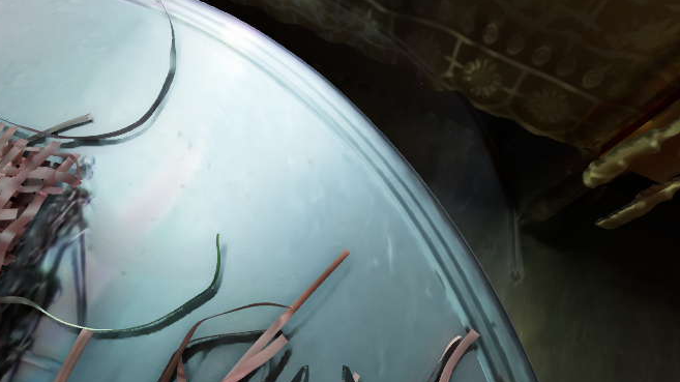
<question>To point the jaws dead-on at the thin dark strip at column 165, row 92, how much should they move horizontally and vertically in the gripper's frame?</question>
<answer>Left by 144 millimetres, up by 127 millimetres</answer>
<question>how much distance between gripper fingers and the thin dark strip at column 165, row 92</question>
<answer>264 millimetres</answer>
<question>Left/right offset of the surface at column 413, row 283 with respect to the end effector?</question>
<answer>Right by 53 millimetres</answer>
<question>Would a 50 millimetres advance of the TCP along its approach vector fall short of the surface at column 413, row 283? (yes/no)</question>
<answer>Yes</answer>
